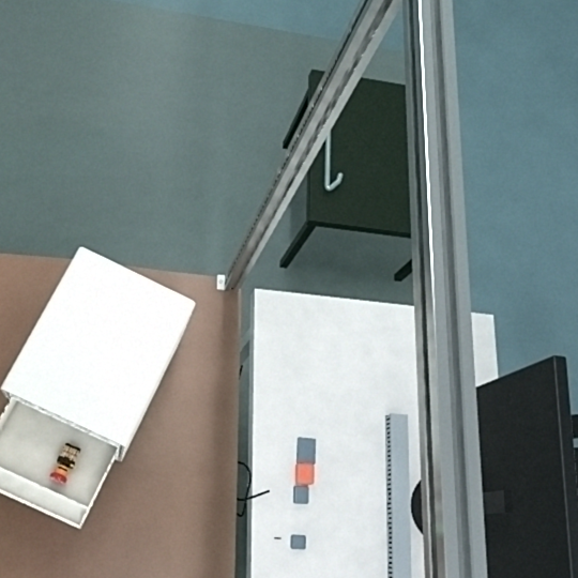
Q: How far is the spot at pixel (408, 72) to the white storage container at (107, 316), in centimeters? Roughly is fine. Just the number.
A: 89
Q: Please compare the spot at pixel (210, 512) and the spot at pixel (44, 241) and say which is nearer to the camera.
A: spot at pixel (210, 512)
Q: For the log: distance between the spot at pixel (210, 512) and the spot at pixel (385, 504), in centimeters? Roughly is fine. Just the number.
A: 47
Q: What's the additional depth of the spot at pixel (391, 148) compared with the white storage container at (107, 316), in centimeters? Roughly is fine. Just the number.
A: 110
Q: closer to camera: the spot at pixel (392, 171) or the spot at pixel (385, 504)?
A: spot at pixel (385, 504)
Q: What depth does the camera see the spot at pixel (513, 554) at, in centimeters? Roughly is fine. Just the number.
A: 151
